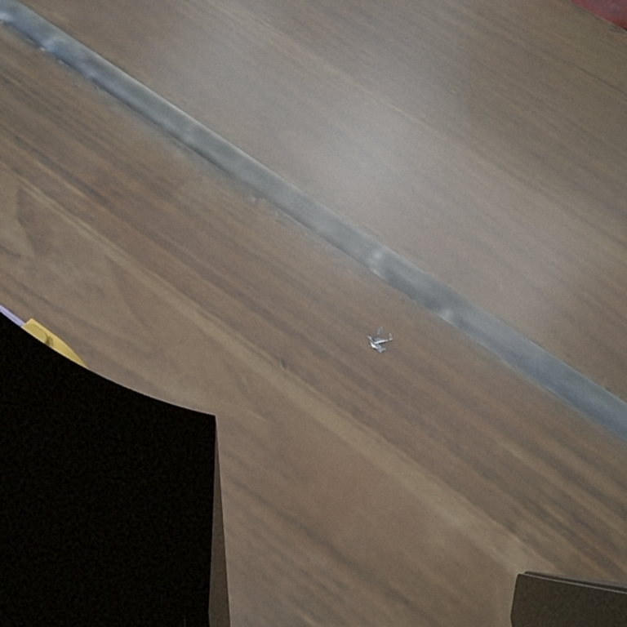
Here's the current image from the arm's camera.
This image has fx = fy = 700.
**Question:** Quick one: depth of pixel [480, 469]? Answer in centimeters. No need to be exact. Number only.
**Answer:** 28

**Question:** For this image, is the camera closer to pixel [235, 522] or not, when compared with pixel [411, 170]?
**Answer:** yes

**Question:** What's the depth to pixel [356, 207]? Answer in centimeters. No need to be exact. Number only.
**Answer:** 35

**Question:** Checking: how far is pixel [494, 259] from pixel [501, 355]? Answer in centimeters. No need to be exact. Number only.
**Answer:** 5

**Question:** Tell me the distance from the viewpoint to pixel [494, 259]. Answer in centimeters. No need to be exact. Number only.
**Answer:** 34

**Question:** I'd like the distance from the camera to pixel [553, 559]. Answer in centimeters. No need to be exact. Number only.
**Answer:** 26

